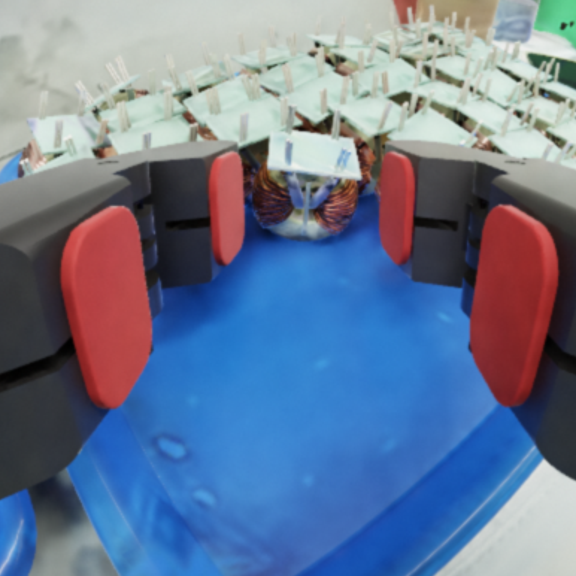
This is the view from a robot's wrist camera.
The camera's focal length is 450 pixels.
Is the spot at pixel (479, 476) farther from the camera than the copper coil at pixel (312, 176)? (yes/no)
=> no
What distance separates the spot at pixel (155, 120) from the camera, in centimetres? Tell me briefly.
=> About 17.2 centimeters from the camera.
how far is it the copper coil at pixel (312, 176) to the spot at pixel (448, 76)
Use centimetres. Tell me briefly.
=> 12.5 centimeters or so.
Estimate the distance from the camera to the spot at pixel (196, 87). Use centimetres. Tell me briefly.
=> Maybe 19.0 centimeters.
Estimate the camera's range to the spot at pixel (329, 254). Use centimetres. Tell me briefly.
=> I'd estimate 18.7 centimeters.
